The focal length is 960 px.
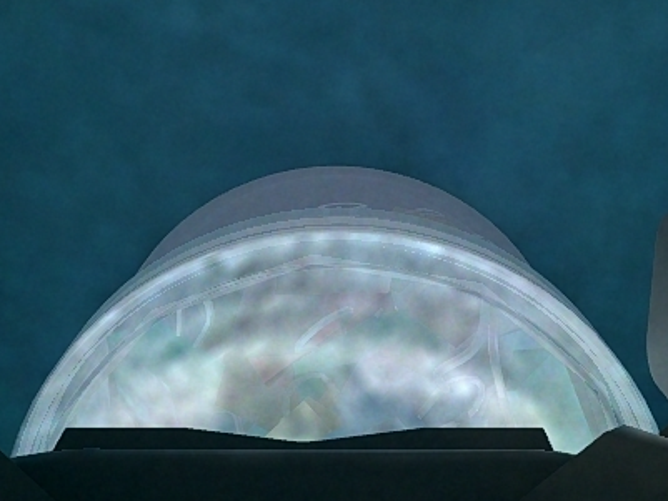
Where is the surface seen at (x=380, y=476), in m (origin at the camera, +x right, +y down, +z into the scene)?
(0.003, 0.013, 0.055)

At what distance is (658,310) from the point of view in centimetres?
12.0

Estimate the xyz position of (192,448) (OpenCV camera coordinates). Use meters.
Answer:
(-0.009, 0.012, 0.060)

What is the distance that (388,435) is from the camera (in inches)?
2.43

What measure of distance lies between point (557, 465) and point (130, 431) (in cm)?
2.7

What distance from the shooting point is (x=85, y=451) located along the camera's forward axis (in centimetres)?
5.8

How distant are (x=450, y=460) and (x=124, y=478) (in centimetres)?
1.9

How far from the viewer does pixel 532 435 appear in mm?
62

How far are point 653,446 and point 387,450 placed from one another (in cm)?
2.1

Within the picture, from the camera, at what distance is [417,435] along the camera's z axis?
0.202 ft

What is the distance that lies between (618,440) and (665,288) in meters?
0.08

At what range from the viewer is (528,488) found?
53 millimetres

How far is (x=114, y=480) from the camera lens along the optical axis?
54 millimetres

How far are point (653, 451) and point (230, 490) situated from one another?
0.93 inches

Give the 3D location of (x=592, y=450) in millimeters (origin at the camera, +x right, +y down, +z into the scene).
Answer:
(11, 8, 40)

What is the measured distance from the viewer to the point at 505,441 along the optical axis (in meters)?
0.06

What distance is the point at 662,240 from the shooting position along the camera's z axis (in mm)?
119
